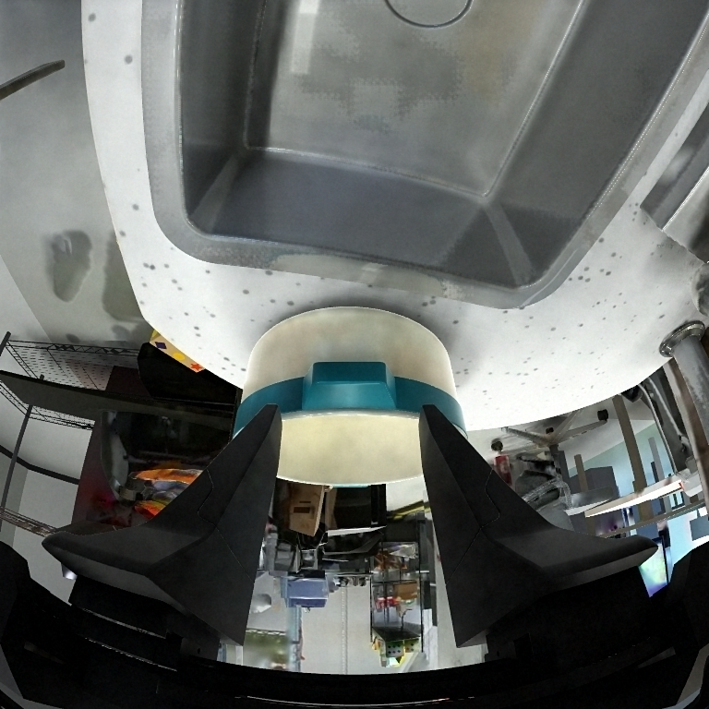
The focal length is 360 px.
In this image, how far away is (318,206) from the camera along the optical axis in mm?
151

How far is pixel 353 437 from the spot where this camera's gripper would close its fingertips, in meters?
0.141

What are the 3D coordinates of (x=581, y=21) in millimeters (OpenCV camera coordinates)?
(105, -155, 88)

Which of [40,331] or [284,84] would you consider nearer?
[284,84]

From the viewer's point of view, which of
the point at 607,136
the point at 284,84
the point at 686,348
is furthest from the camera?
the point at 686,348

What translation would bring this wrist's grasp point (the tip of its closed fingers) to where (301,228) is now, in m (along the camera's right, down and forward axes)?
(-0.021, -0.073, 0.027)

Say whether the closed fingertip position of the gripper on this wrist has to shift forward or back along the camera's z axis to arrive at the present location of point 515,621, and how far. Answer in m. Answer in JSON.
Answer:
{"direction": "back", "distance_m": 0.063}

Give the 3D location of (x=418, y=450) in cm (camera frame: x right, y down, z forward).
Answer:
(4.2, 6.2, 22.5)

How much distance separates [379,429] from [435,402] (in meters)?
0.109

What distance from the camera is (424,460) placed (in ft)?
0.344

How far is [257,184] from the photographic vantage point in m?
0.150

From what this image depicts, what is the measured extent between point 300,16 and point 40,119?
0.845 m

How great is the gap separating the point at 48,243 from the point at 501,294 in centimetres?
116.2

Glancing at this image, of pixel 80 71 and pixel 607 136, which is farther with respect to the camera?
pixel 80 71

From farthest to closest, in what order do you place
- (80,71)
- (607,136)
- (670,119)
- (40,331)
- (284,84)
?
1. (40,331)
2. (80,71)
3. (284,84)
4. (607,136)
5. (670,119)

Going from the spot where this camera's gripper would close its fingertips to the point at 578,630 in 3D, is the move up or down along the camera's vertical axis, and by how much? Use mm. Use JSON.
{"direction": "down", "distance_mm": 26}

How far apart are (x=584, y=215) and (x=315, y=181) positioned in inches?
4.91

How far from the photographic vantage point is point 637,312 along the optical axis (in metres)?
0.170

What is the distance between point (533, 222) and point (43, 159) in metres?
0.996

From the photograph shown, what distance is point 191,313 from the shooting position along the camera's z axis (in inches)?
6.88

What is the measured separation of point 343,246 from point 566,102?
0.421 ft

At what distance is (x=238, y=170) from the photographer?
151 millimetres

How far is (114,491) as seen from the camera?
0.932 m

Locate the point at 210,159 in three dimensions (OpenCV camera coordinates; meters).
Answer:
(-0.061, -0.082, 0.125)

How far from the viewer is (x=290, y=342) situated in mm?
159

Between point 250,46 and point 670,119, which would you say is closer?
point 670,119

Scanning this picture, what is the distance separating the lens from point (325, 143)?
0.162 metres
